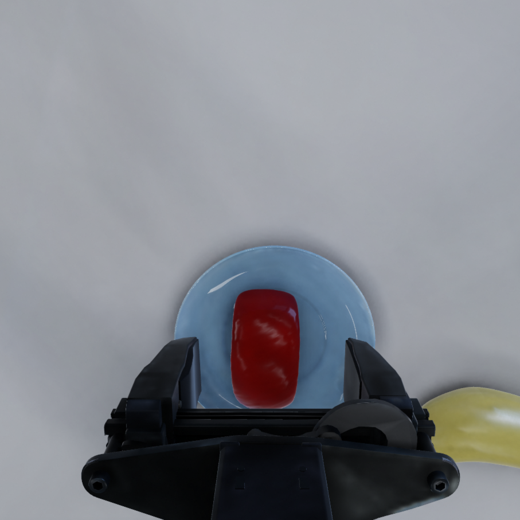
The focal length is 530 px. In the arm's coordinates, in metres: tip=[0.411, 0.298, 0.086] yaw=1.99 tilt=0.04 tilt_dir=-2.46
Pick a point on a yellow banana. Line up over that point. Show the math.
Yellow banana: at (499, 422)
Going straight down, the gripper lands at: (268, 343)
Gap right in the picture ≈ 0.101 m
Gap up in the picture ≈ -0.036 m
Picture right, in the arm's axes = (cos(yaw), sin(yaw)) = (cos(1.99), sin(1.99)) = (-0.407, 0.913)
Picture up, in the arm's axes = (-sin(yaw), cos(yaw)) = (-0.913, -0.407)
Move = gap right × picture right + gap up × picture up = 0.101 × (-0.407, 0.913) + (-0.036) × (-0.913, -0.407) = (-0.008, 0.107) m
Goal = tip + move = (0.411, 0.298) + (-0.008, 0.107) = (0.403, 0.405) m
Distance to move = √((-0.008)² + 0.107²) = 0.107 m
Lined up before moving (within 0.02 m)? 0.107 ≥ 0.02, so no
